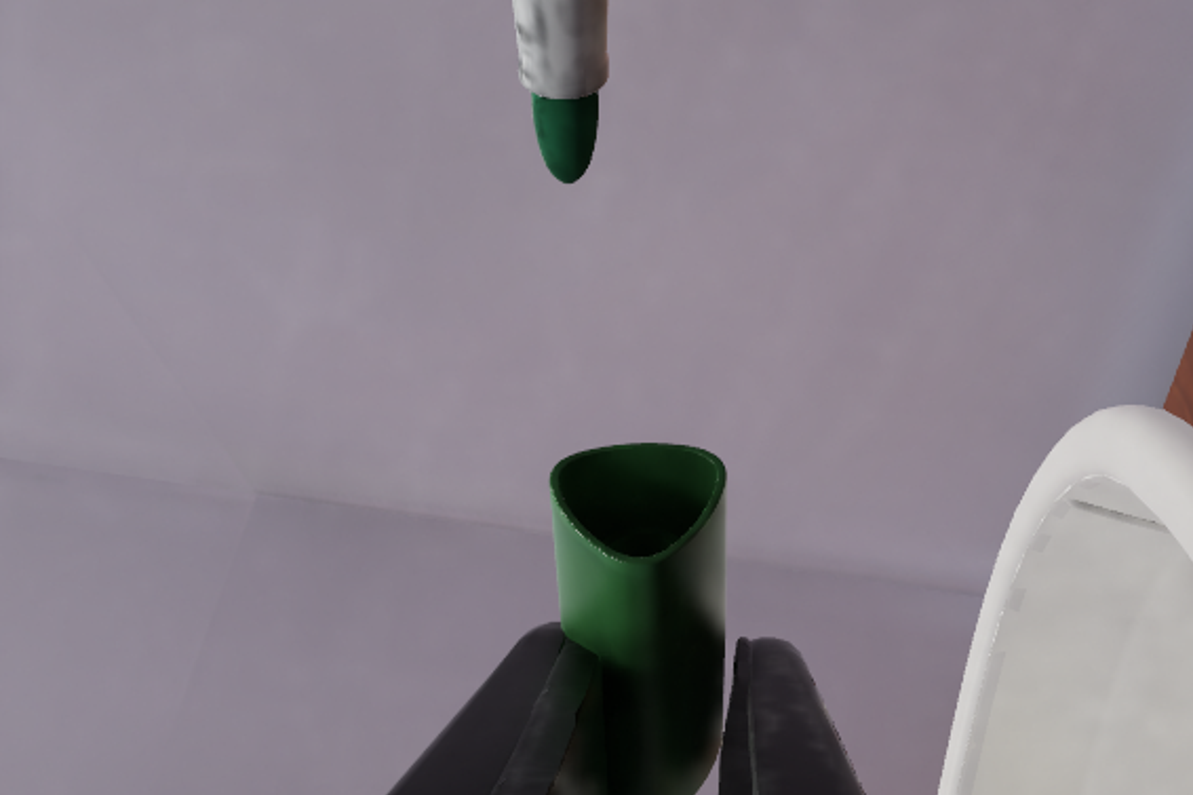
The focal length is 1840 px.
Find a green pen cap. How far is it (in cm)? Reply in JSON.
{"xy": [658, 749], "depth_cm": 14.0}
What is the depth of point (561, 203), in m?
0.83
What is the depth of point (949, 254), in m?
0.85
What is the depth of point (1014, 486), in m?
0.94
